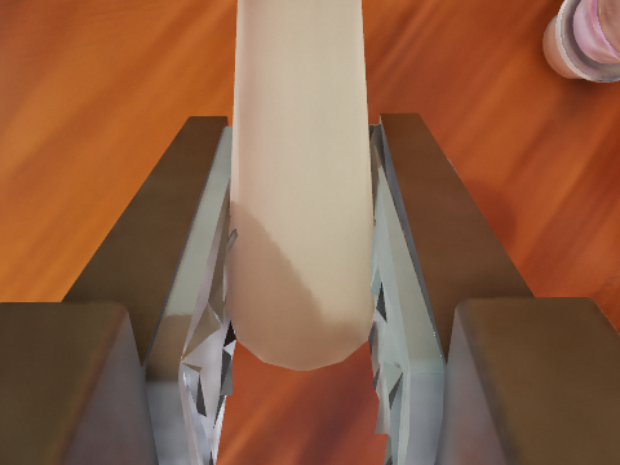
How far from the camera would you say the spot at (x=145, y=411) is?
34mm
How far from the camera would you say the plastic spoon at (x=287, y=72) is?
60mm
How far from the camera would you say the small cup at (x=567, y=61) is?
236mm
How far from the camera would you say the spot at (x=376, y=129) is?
65mm
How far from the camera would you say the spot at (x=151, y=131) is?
241mm
